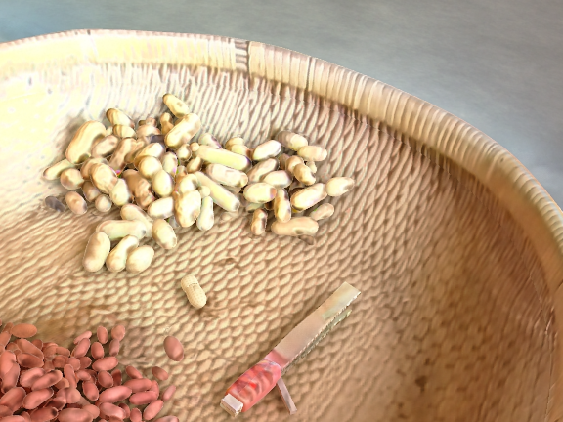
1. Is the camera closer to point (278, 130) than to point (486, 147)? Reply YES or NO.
NO
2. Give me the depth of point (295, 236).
57.2 cm
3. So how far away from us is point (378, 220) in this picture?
57.6 cm
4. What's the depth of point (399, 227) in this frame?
56.6 cm
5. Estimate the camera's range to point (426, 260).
54.3 cm
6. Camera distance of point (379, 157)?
58.6 cm
